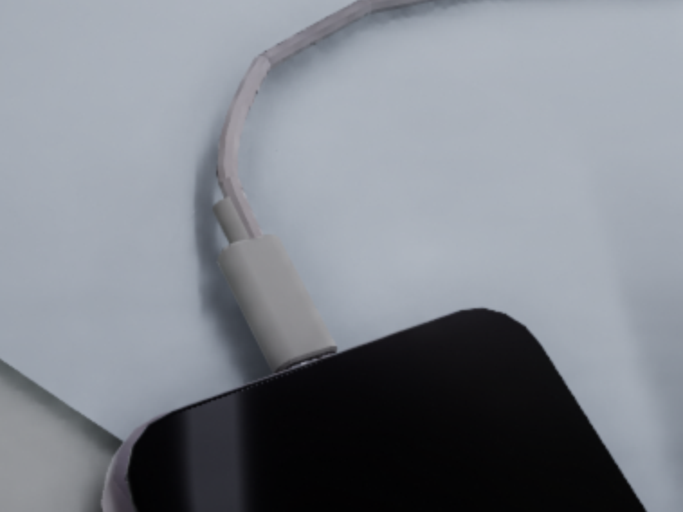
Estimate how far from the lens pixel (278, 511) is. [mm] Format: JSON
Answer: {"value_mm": 164}
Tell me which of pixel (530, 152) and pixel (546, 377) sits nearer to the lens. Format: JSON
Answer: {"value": "pixel (546, 377)"}
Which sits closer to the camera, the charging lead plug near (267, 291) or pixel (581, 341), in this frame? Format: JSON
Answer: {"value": "charging lead plug near (267, 291)"}
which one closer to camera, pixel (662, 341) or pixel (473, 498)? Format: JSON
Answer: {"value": "pixel (473, 498)"}
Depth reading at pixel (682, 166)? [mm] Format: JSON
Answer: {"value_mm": 252}
